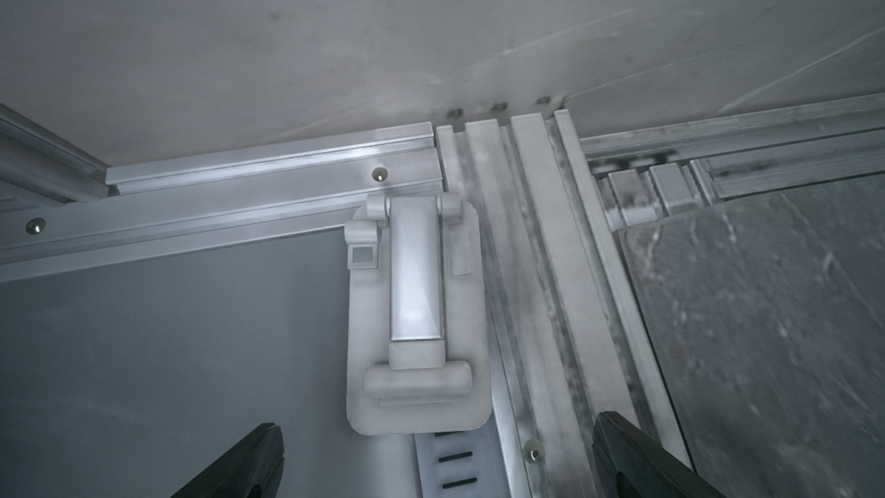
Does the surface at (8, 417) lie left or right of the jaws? left
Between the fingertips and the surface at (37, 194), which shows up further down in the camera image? the fingertips
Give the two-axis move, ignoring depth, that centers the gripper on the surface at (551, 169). 7.1 centimetres right, 5.5 centimetres up
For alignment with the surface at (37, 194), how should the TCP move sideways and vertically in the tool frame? 20.5 centimetres left, 4.9 centimetres up
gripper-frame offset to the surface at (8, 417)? 20.0 centimetres left, 4.2 centimetres down, 4.5 centimetres forward
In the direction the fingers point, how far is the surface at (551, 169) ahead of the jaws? approximately 13.4 centimetres
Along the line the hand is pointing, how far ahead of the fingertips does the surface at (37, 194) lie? approximately 10.1 centimetres
